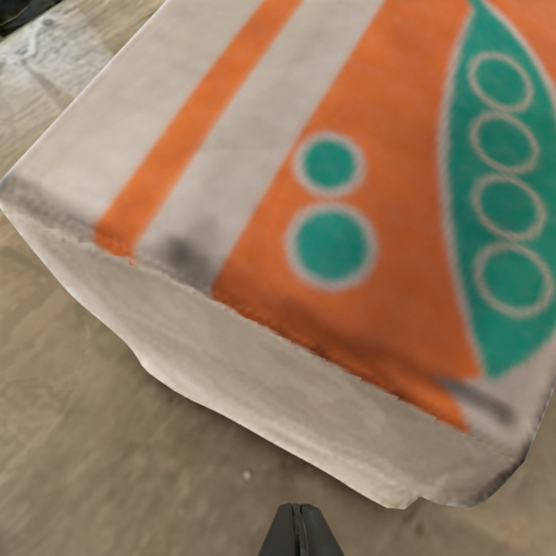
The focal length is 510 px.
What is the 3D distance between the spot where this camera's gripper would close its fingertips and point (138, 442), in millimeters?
83

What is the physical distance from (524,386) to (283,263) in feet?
0.116

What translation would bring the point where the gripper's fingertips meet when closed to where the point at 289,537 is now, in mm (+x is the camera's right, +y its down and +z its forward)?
(-1, -7, -13)

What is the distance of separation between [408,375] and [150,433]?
115 mm

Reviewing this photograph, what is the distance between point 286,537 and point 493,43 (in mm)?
87

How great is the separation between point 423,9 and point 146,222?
0.059 m

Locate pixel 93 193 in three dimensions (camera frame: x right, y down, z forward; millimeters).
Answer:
(-27, -12, 74)

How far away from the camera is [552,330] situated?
6.8 cm

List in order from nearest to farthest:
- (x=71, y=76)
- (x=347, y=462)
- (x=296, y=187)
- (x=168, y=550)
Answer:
(x=296, y=187) → (x=347, y=462) → (x=168, y=550) → (x=71, y=76)

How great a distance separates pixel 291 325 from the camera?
0.224 feet

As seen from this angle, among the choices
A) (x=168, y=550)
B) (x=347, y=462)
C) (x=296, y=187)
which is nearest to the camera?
(x=296, y=187)

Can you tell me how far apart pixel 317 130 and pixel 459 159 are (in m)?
0.022

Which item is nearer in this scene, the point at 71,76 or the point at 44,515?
the point at 44,515

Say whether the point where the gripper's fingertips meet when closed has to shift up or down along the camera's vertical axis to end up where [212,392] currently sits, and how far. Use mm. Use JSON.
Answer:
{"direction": "up", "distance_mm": 20}

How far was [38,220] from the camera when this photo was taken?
74 millimetres

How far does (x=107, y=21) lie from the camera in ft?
0.816

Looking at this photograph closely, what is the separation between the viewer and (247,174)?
0.075 metres

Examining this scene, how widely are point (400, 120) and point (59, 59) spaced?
21.4 cm

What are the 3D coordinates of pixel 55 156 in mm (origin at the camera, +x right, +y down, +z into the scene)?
(-33, -18, 76)

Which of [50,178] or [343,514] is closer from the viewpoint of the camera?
[50,178]

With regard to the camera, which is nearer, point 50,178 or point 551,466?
point 50,178

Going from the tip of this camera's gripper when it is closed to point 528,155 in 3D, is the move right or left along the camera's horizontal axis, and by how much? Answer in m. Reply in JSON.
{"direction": "right", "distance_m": 0.037}

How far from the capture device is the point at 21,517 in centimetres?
14.9

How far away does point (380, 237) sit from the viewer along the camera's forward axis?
7.2 centimetres

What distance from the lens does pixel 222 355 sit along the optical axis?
0.275 ft

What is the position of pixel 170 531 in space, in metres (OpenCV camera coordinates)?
(-0.031, 0.073, 0.147)

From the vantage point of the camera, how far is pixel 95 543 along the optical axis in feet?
0.478
